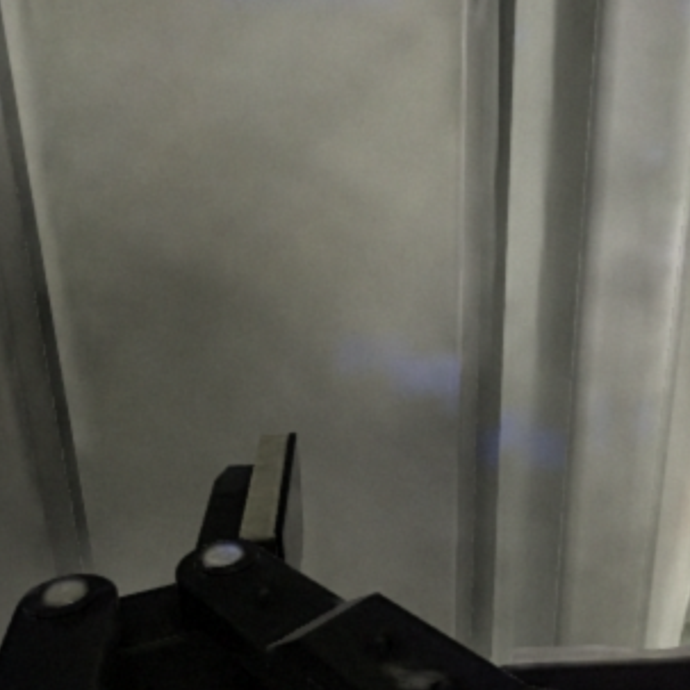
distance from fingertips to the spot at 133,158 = 197 mm
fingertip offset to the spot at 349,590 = Left 36 mm, down 121 mm and forward 124 mm
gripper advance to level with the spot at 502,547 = 111 mm
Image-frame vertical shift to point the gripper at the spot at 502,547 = Down
